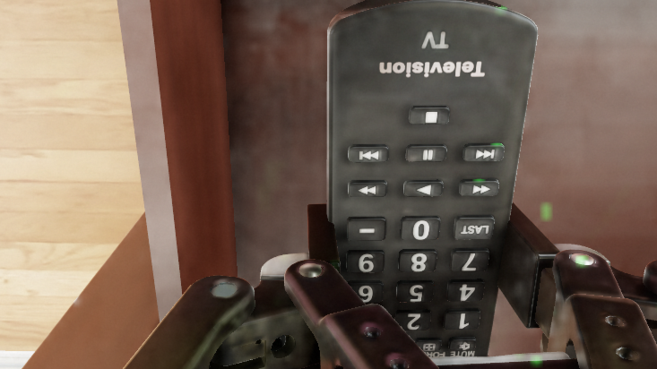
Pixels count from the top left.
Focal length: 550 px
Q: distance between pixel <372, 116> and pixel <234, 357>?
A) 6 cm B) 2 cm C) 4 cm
A
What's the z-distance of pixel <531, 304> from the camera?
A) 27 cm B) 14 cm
B
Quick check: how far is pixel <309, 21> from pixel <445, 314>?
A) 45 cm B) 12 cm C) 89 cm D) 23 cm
B
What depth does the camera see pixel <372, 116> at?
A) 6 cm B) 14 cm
B
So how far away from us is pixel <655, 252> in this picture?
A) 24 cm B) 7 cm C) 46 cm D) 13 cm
A
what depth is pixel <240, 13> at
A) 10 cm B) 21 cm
B
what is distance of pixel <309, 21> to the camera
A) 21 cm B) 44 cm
A
